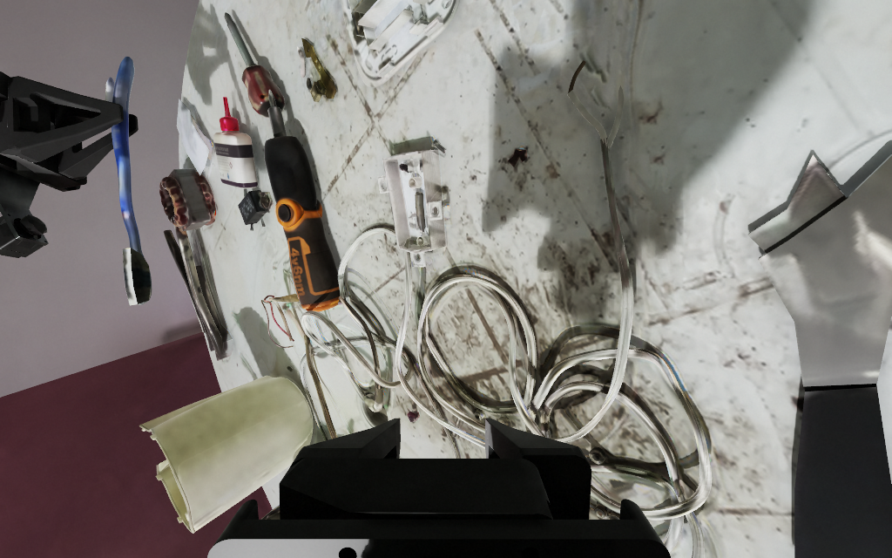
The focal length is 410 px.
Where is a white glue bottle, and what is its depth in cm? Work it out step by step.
Position in the image: (237, 152)
Edge pixels: (231, 130), (239, 188)
Size in pixels = sqrt((239 - 231)**2 + (188 - 130)**2) = 59 px
Real size ~ 6.6 cm
Distance from the camera = focal length * real size / size in pixels = 410 * 6.6 / 59 = 45.9 cm
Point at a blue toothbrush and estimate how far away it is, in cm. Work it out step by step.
Position in the image: (142, 291)
Edge pixels: (118, 70), (137, 304)
Size in pixels = sqrt((137 - 118)**2 + (304 - 70)**2) = 235 px
Real size ~ 20.9 cm
Distance from the camera = focal length * real size / size in pixels = 410 * 20.9 / 235 = 36.5 cm
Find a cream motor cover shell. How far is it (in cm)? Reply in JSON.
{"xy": [201, 453], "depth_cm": 46.5}
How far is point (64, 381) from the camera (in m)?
1.309
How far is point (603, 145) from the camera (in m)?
0.202
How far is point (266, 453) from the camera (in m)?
0.512
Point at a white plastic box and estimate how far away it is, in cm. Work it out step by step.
Position in the image: (421, 166)
Edge pixels: (406, 152), (416, 266)
Size in pixels = sqrt((416 - 406)**2 + (266 - 152)**2) = 114 px
Real size ~ 8.8 cm
Distance from the camera = focal length * real size / size in pixels = 410 * 8.8 / 114 = 31.6 cm
